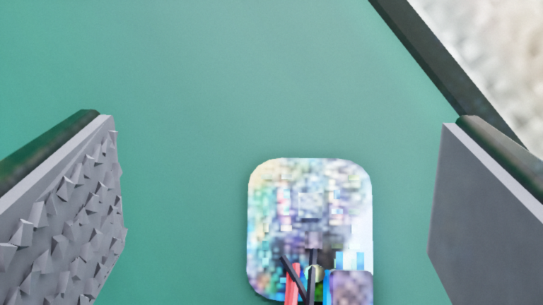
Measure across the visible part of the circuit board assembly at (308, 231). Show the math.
Real size ≈ 3.7 cm
Edge pixels: (247, 231), (372, 231)
Size in the image = 372 - 247 = 125 px
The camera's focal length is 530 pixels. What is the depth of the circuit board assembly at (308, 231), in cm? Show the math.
Distance = focal length × real size / size in the image = 530 × 3.7 / 125 = 15.7 cm
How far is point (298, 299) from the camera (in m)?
0.153
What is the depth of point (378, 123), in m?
0.163
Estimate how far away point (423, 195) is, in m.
0.159
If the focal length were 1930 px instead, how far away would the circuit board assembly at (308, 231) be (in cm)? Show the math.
Distance = focal length × real size / size in the image = 1930 × 3.7 / 125 = 57.1 cm
